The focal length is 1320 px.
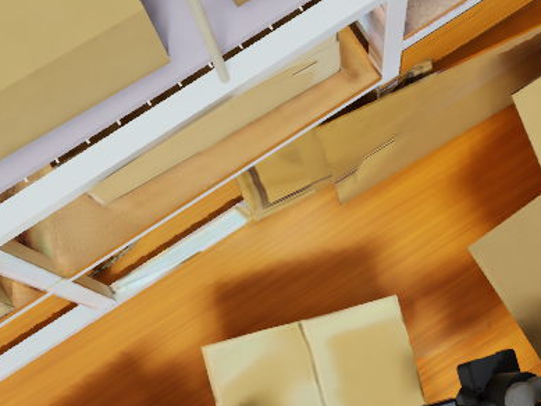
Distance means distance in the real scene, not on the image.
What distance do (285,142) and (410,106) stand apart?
18.8cm

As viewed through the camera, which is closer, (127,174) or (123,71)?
(123,71)

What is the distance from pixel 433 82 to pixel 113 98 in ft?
1.662

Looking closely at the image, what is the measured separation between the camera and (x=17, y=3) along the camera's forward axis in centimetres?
101.2

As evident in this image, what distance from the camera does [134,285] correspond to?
176.4 cm

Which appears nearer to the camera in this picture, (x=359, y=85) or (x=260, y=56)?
(x=260, y=56)

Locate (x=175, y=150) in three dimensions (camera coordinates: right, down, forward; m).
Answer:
(-0.100, -0.055, 1.391)

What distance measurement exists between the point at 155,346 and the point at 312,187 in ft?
0.987

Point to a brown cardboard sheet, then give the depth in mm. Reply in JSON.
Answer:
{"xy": [376, 155], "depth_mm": 1673}

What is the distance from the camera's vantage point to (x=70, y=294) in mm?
1539

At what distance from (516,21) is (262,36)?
1.706 ft

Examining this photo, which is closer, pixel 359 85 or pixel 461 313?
pixel 359 85

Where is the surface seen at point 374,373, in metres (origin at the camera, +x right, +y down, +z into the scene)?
(0.126, 0.206, 1.596)

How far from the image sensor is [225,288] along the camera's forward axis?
5.845 feet

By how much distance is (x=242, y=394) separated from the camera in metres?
1.603

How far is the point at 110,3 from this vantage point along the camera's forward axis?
1007 millimetres

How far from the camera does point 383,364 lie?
1.596 meters

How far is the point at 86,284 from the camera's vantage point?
158.7cm
